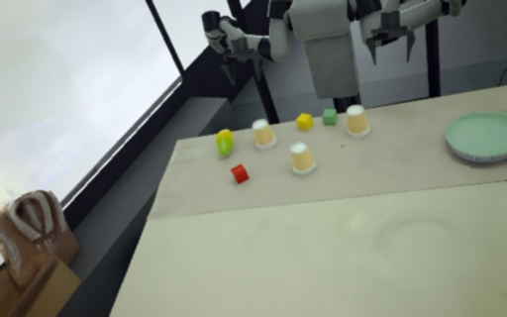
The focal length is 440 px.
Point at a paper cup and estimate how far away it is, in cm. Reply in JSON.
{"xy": [354, 115], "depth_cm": 133.0}
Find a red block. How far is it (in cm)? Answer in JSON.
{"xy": [237, 174], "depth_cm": 135.6}
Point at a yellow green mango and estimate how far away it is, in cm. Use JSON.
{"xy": [223, 147], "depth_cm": 147.7}
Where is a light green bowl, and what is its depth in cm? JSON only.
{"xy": [463, 136], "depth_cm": 122.3}
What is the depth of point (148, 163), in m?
2.440
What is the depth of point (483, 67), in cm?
269.0
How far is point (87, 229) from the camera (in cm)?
217.7
